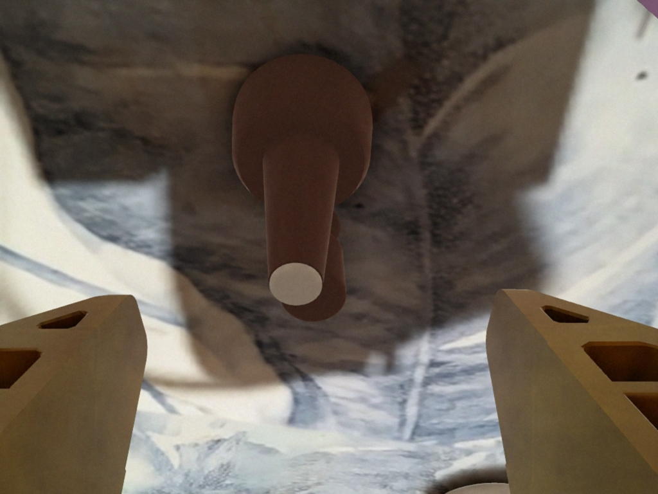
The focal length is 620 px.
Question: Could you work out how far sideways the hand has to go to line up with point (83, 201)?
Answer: Left by 6.1 cm

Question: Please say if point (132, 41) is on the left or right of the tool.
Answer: Left

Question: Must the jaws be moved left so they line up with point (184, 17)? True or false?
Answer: True

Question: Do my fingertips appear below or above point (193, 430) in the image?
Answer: Above

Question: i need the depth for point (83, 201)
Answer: About 15.8 cm

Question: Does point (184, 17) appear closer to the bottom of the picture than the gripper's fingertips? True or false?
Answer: False

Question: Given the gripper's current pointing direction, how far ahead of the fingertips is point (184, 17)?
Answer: About 5.5 cm

